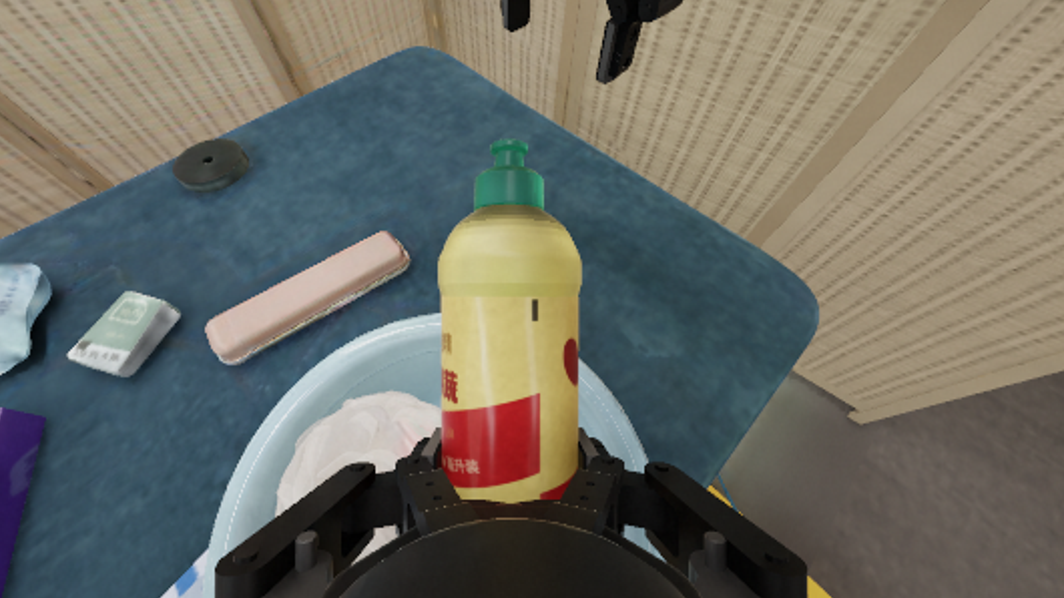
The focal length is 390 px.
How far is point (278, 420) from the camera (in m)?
0.25
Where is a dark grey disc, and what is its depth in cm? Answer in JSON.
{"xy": [225, 159], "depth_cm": 48.6}
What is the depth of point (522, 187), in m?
0.16
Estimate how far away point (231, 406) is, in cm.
34.7
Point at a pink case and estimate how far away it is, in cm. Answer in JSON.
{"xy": [384, 253], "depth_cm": 40.0}
